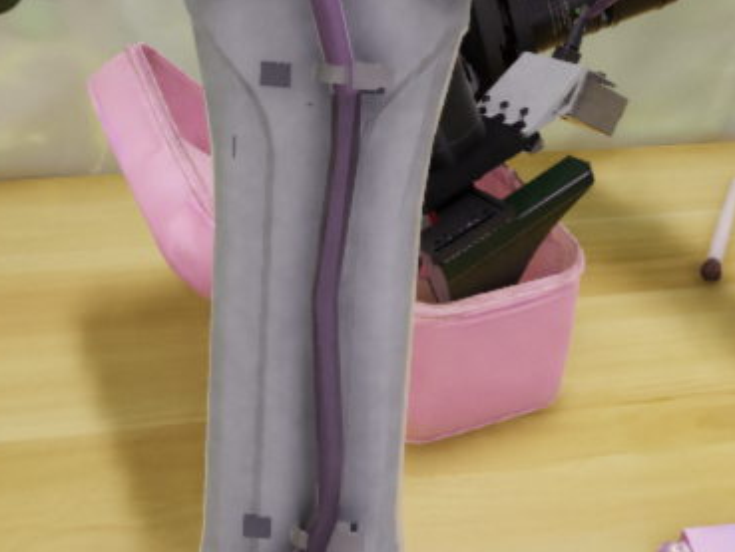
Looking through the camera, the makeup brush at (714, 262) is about 678 millimetres away.
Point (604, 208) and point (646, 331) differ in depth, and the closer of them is point (646, 331).
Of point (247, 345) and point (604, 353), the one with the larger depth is point (604, 353).
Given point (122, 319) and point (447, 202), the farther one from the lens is point (122, 319).
